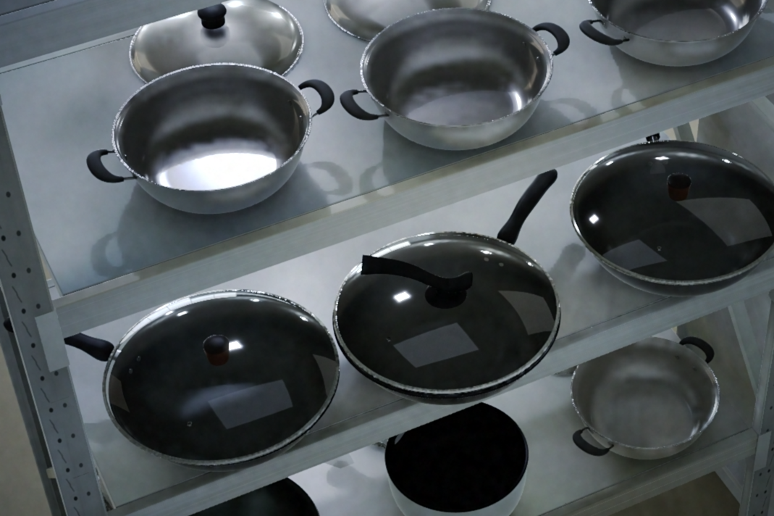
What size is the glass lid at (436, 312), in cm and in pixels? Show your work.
Physical size ≈ 32.9 cm
Opposite edges: (333, 312), (560, 312)
Size in the image = 560 - 333 = 227 px
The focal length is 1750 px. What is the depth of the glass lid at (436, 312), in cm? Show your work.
Distance from the camera = focal length × physical size / size in the image = 1750 × 32.9 / 227 = 253.6 cm
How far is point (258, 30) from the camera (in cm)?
244.6
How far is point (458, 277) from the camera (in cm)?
251.1
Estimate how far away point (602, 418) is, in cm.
304.8
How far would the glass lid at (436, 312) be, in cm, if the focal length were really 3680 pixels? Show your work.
Distance from the camera = focal length × physical size / size in the image = 3680 × 32.9 / 227 = 533.4 cm
